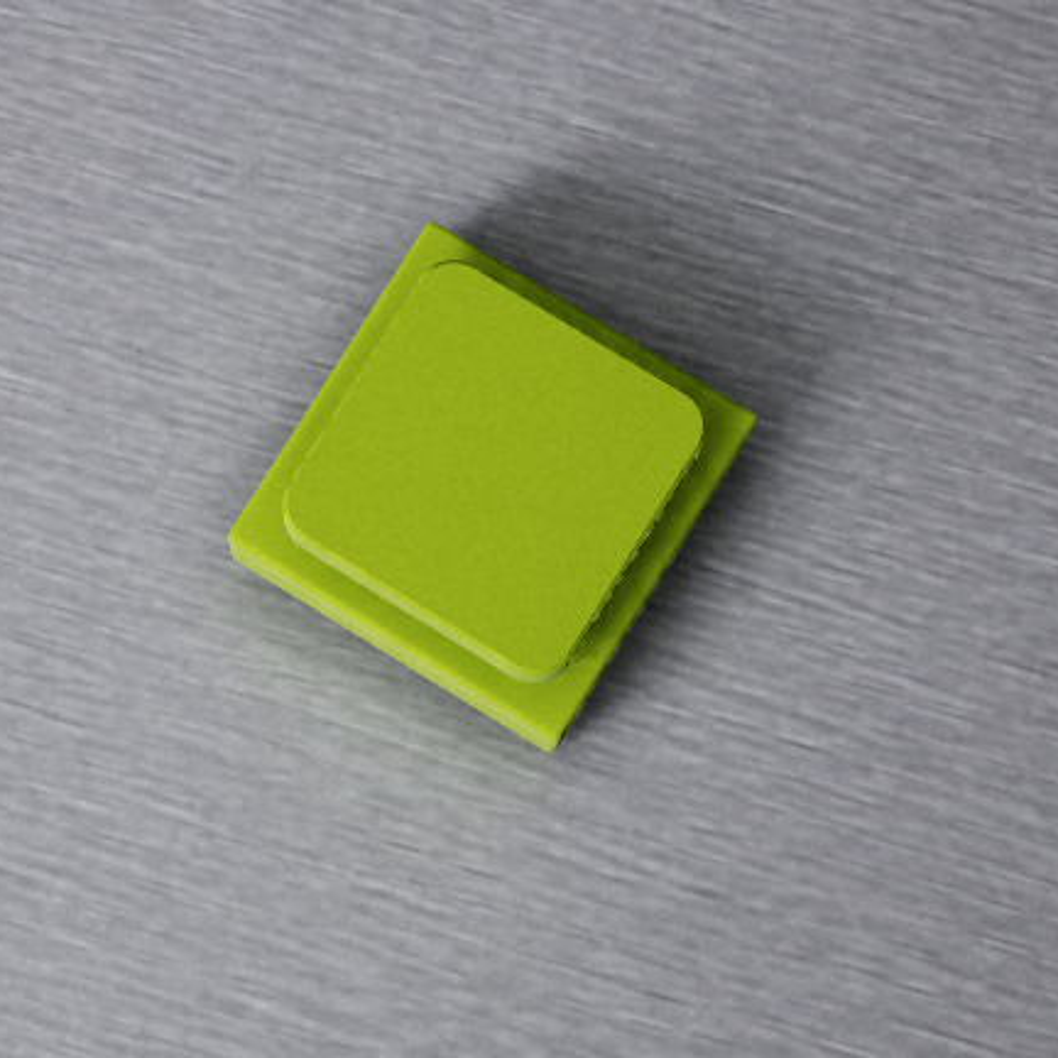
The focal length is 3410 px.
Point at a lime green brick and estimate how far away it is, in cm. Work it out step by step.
Pixel: (468, 493)
Opposite edges: (385, 653), (593, 316)
Size in the image = sqrt((593 - 385)^2 + (653 - 316)^2) = 396 px
Physical size ≈ 3.3 cm
Depth = focal length * physical size / size in the image = 3410 * 3.3 / 396 = 28.4 cm
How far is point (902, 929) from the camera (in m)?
0.28
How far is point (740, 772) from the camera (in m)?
0.28
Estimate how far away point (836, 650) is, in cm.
28.3
